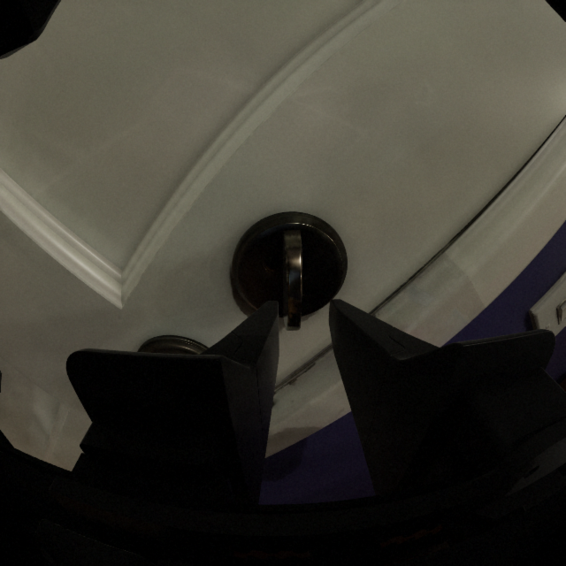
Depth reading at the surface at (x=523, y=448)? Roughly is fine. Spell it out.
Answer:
one inch
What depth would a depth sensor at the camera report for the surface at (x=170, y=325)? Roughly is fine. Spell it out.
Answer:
seven inches
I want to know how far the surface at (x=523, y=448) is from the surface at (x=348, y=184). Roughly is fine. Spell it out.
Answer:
five inches
